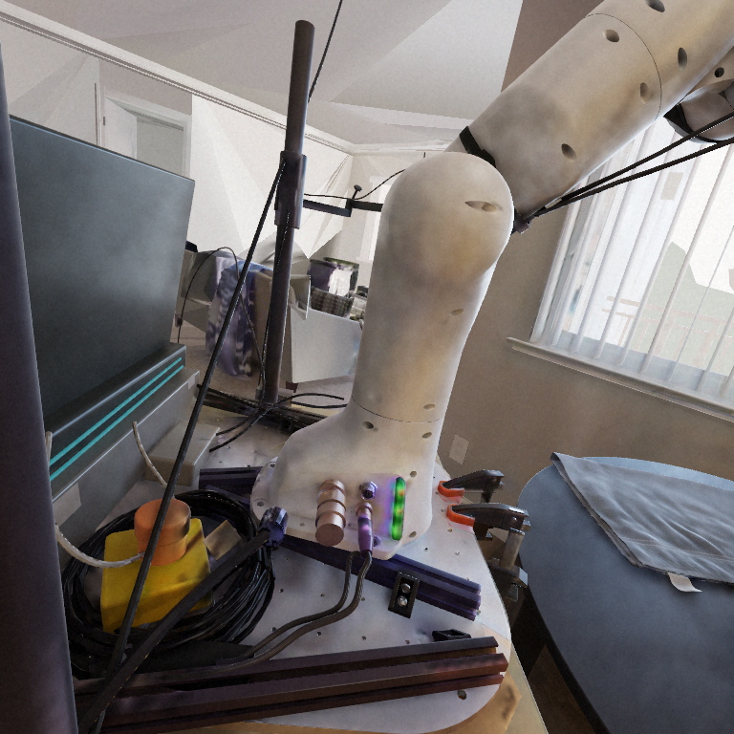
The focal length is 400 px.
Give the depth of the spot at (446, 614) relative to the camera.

Approximately 39.7 centimeters

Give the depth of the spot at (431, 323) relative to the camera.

Approximately 36.1 centimeters

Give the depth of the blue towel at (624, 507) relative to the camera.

Approximately 78.2 centimeters

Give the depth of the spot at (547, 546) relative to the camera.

Approximately 63.7 centimeters

